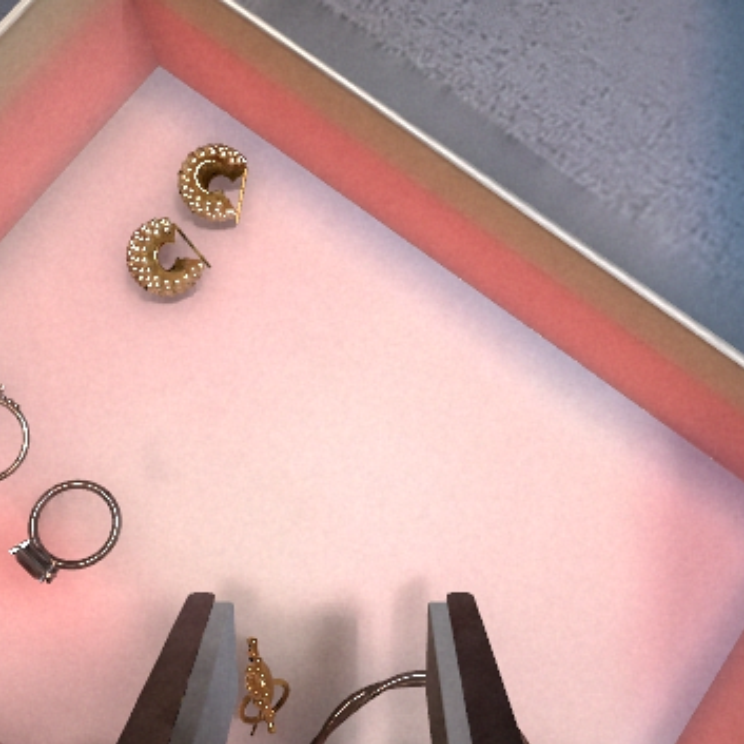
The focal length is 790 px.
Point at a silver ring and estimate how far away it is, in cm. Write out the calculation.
Pixel: (32, 559)
Edges: (38, 501), (98, 562)
Span in pixels = sqrt((98 - 38)^2 + (562 - 501)^2) = 86 px
Real span: about 1.9 cm
Depth = focal length * real span / span in pixels = 790 * 1.9 / 86 = 17.5 cm
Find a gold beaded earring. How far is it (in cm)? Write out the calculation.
Pixel: (140, 251)
Edges: (136, 229), (187, 289)
Span in pixels = sqrt((187 - 136)^2 + (289 - 229)^2) = 79 px
Real span: about 1.8 cm
Depth = focal length * real span / span in pixels = 790 * 1.8 / 79 = 18.0 cm
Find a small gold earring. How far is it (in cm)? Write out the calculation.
Pixel: (218, 205)
Edges: (208, 219), (214, 145)
Span in pixels = sqrt((214 - 208)^2 + (219 - 145)^2) = 74 px
Real span: about 1.7 cm
Depth = focal length * real span / span in pixels = 790 * 1.7 / 74 = 18.1 cm
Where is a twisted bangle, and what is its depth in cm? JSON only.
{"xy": [327, 730], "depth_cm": 17.2}
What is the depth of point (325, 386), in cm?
18.9
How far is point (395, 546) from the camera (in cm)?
18.3
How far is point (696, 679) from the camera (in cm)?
18.2
